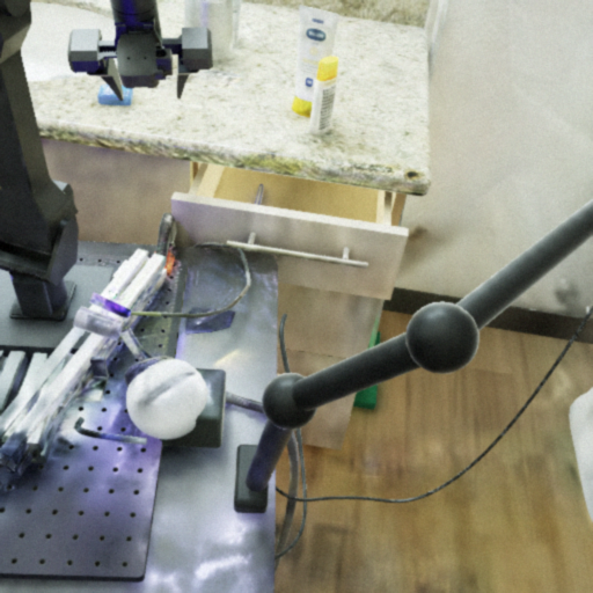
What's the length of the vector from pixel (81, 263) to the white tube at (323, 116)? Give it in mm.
420
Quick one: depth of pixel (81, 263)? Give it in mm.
913
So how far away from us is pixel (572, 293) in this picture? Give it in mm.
1808
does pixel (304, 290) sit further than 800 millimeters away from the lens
Yes.
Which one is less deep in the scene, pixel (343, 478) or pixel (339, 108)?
pixel (339, 108)
